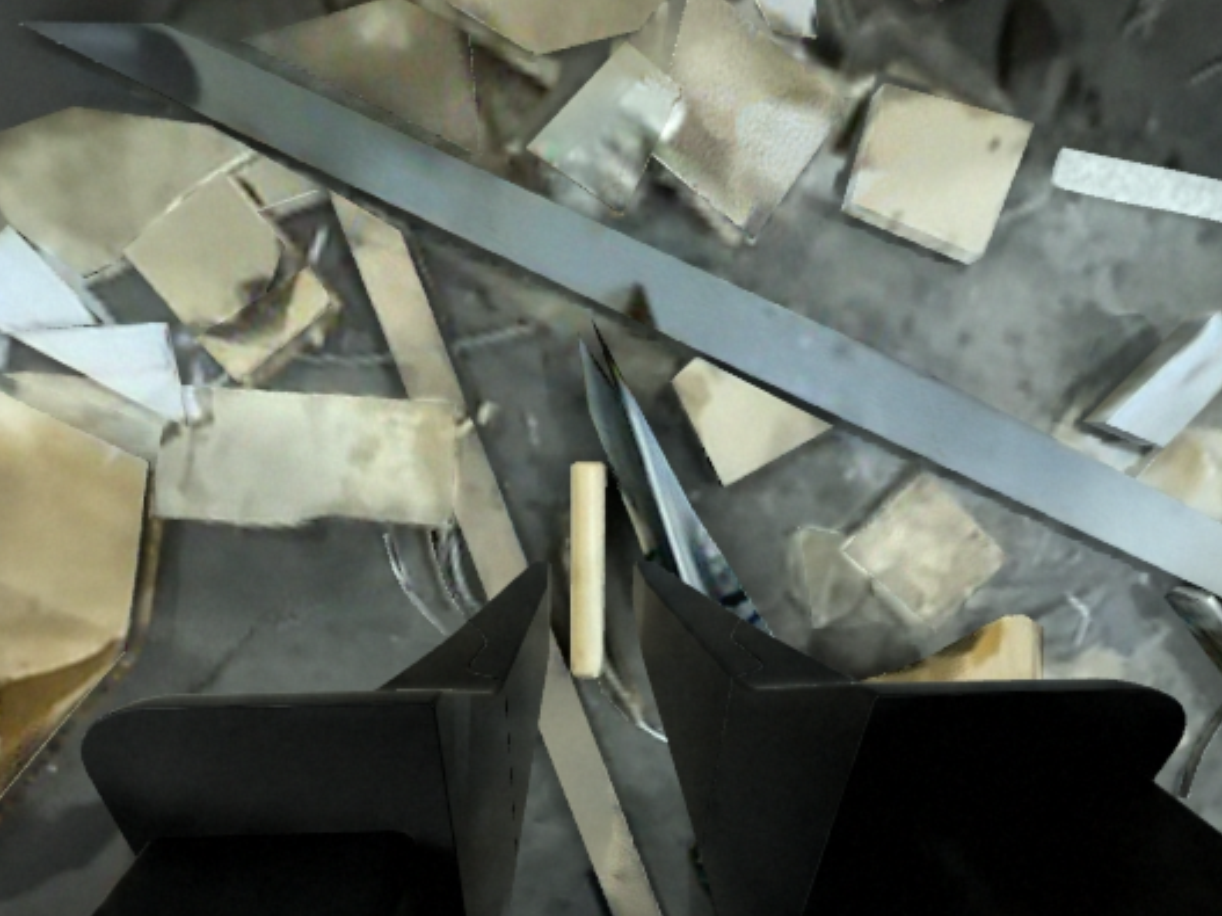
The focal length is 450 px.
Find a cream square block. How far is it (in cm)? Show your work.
Pixel: (965, 156)
Edges: (860, 139), (1006, 195)
Size in the image = sqrt((1006 - 860)^2 + (195 - 139)^2) = 156 px
Physical size ≈ 4.7 cm
Depth = focal length * physical size / size in the image = 450 * 4.7 / 156 = 13.6 cm
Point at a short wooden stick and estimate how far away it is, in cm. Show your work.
Pixel: (594, 578)
Edges: (587, 462), (587, 677)
Size in the image = 677 - 462 = 215 px
Physical size ≈ 6.9 cm
Depth = focal length * physical size / size in the image = 450 * 6.9 / 215 = 14.4 cm
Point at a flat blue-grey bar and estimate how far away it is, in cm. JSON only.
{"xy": [1051, 483], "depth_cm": 14.8}
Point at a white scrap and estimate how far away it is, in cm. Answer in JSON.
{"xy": [5, 291], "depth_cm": 12.6}
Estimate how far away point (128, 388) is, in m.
0.131
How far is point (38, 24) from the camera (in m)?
0.121
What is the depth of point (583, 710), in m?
0.155
